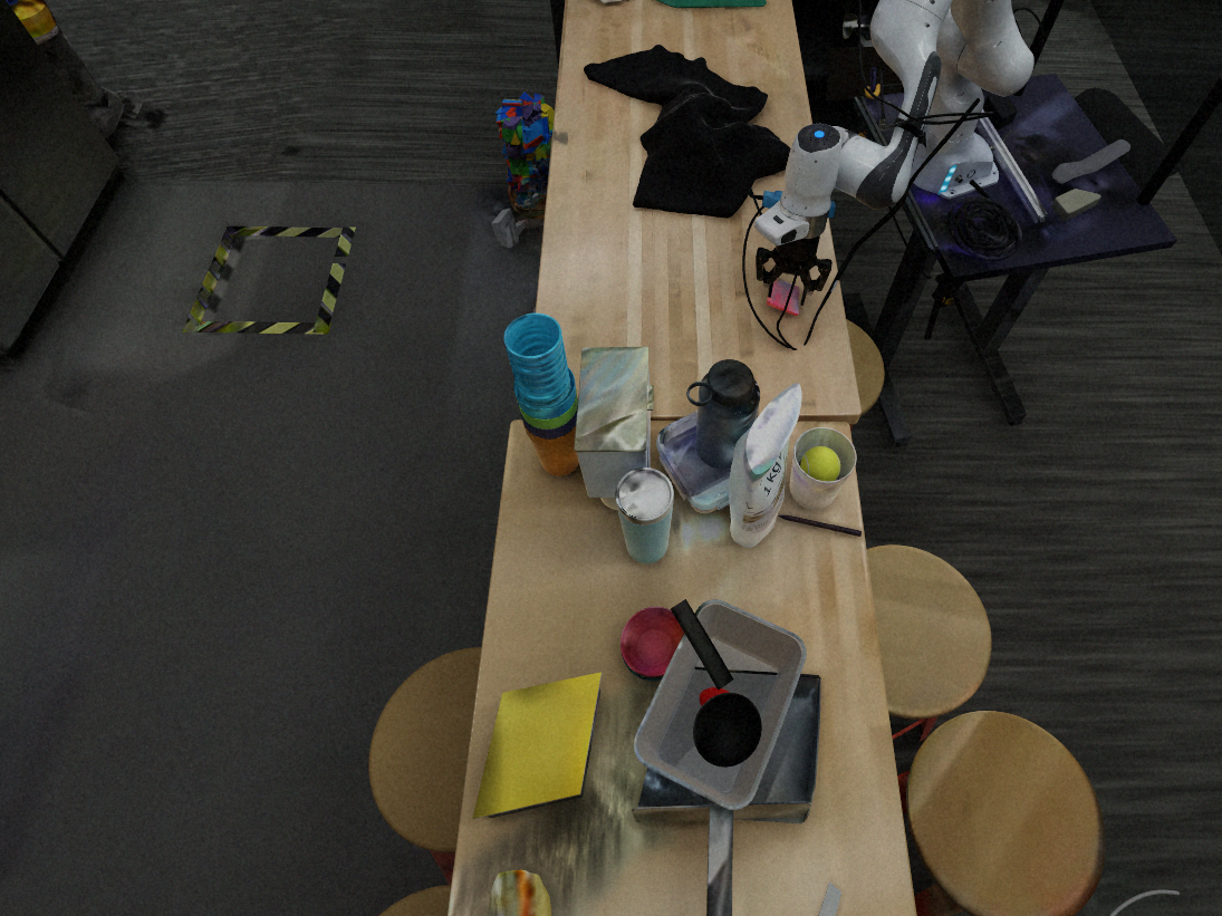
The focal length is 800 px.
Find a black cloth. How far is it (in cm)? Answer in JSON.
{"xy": [685, 165], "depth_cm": 169.4}
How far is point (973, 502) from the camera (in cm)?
246.4
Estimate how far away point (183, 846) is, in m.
1.872
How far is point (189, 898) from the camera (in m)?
1.817
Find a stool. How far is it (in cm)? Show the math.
Pixel: (972, 804)
Opposite edges: (907, 815), (1102, 815)
Size in the image = 1102 − 907 = 195 px
Physical size ≈ 33.6 cm
Distance = focal length × physical size / size in the image = 800 × 33.6 / 195 = 137.8 cm
